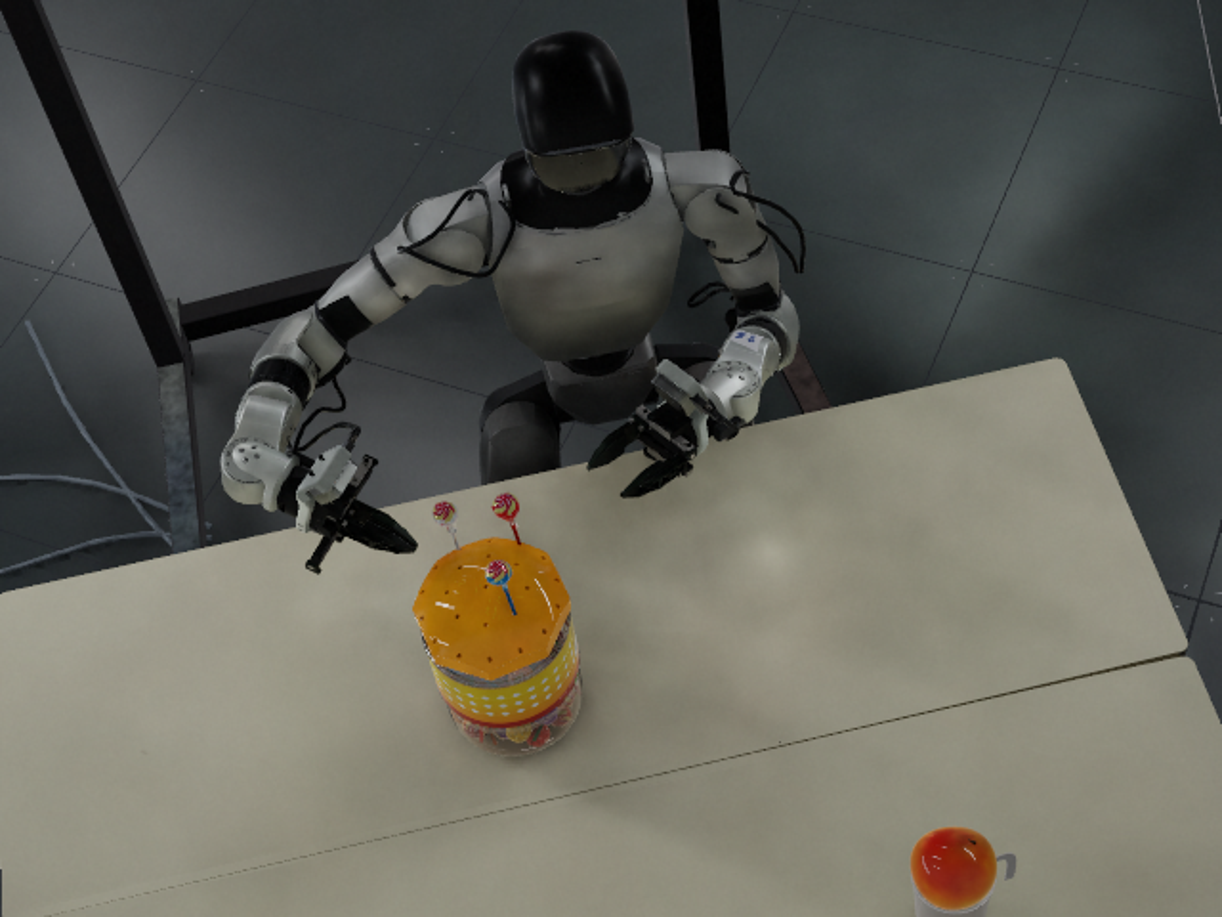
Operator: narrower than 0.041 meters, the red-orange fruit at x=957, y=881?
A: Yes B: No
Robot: B
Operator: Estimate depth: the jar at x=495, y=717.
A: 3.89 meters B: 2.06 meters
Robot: B
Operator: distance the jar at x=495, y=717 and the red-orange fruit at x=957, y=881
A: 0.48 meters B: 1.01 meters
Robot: A
